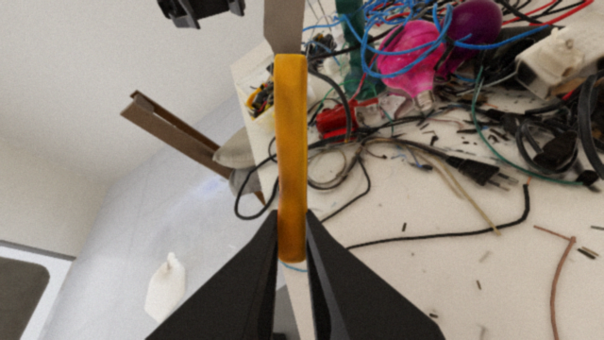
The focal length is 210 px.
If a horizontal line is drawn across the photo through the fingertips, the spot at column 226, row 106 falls above it.
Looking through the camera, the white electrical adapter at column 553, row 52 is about 204 mm away.
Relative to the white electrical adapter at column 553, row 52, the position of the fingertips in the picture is lower.
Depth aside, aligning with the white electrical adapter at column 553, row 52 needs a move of 257 mm to the right and 75 mm up.
